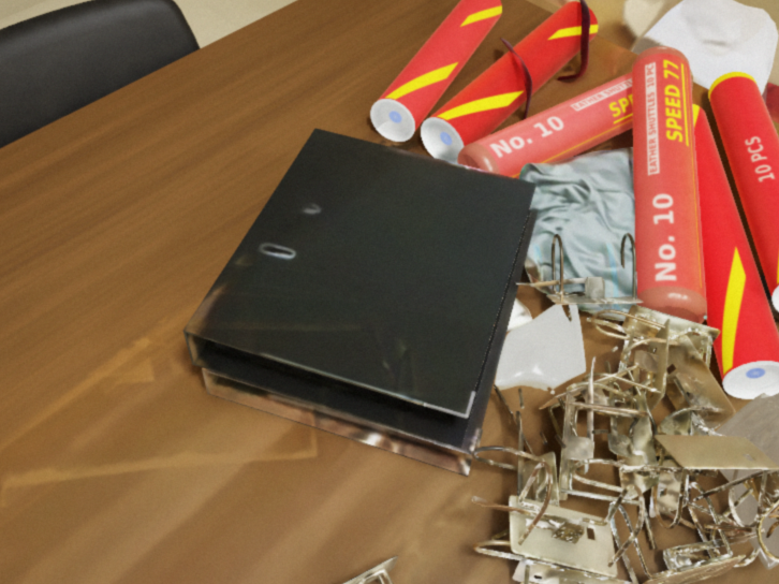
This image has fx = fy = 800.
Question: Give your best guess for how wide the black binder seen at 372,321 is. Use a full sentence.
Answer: The black binder seen at 372,321 measures 0.283 meters across.

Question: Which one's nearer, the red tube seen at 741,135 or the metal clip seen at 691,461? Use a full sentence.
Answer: In this photo, of the red tube seen at 741,135 and the metal clip seen at 691,461, the one closer to the camera is the metal clip.

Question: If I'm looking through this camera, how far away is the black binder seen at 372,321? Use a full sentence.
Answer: The distance from the camera to the black binder seen at 372,321 is 0.785 meters.

